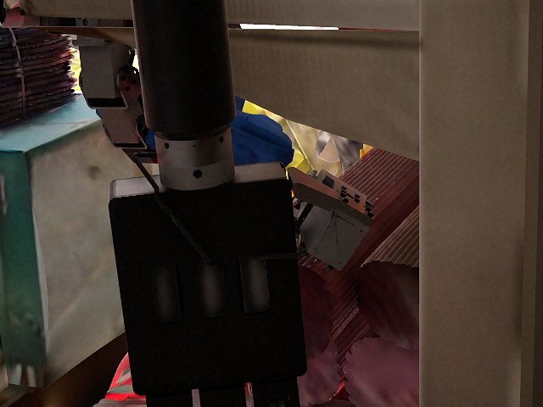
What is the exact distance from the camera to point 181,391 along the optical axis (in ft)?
2.699

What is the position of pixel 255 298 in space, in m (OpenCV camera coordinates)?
(-0.009, 0.054, 0.815)

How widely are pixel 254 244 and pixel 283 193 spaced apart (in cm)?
3.4

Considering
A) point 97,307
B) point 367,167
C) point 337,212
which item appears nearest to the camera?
point 337,212

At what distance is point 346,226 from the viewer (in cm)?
78.8

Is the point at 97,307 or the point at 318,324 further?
the point at 97,307

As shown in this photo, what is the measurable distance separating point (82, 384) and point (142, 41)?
148.2cm

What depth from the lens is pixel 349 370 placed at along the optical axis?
988mm

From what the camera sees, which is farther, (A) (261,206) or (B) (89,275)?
(B) (89,275)

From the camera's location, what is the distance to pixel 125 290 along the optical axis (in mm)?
799

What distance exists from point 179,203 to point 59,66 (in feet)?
4.534

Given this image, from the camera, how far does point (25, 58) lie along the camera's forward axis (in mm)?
2044

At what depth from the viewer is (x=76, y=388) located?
216.3 centimetres

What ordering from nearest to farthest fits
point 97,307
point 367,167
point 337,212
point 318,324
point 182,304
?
point 337,212, point 182,304, point 318,324, point 367,167, point 97,307

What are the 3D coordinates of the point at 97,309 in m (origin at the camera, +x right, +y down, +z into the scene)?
(-0.255, 0.155, 2.090)

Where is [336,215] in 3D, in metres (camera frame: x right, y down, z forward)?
(0.036, 0.007, 0.787)

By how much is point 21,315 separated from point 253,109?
727 millimetres

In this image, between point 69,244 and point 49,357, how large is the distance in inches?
6.33

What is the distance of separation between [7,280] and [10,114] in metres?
0.243

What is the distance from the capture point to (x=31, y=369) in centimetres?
200.5

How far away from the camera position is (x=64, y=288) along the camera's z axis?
77.93 inches

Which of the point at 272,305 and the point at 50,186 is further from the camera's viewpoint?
the point at 50,186

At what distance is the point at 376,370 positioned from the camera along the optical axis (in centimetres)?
98.0
